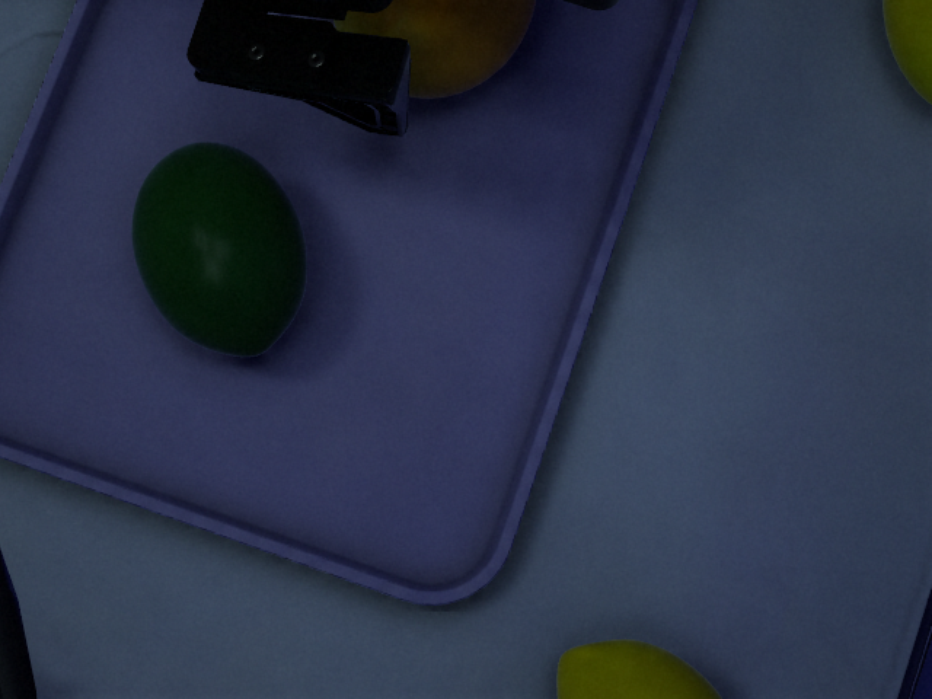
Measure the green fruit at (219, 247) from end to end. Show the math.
True size ≈ 6.8 cm
Endpoints: (147, 175), (292, 321)
Size in pixels = √((292 - 147)² + (321 - 175)²) = 206 px
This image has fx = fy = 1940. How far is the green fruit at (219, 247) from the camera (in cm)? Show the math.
Distance = focal length · true size / size in pixels = 1940 · 6.8 / 206 = 64.0 cm
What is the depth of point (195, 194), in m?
0.630
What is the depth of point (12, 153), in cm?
69.7
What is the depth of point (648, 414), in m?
0.669
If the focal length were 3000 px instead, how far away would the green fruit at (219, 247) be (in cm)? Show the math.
Distance = focal length · true size / size in pixels = 3000 · 6.8 / 206 = 99.0 cm
